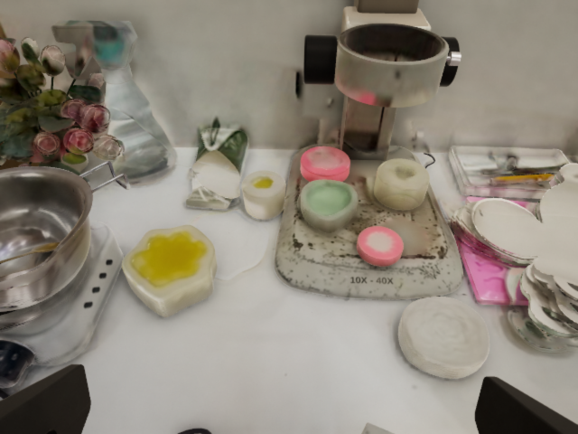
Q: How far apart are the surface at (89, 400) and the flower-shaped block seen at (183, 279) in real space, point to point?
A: About 0.273 meters.
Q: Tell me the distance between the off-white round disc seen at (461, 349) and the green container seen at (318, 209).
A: About 0.186 meters.
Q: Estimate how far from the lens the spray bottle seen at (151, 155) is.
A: About 0.494 meters.
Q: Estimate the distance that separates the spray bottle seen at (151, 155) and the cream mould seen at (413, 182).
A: About 0.307 meters.
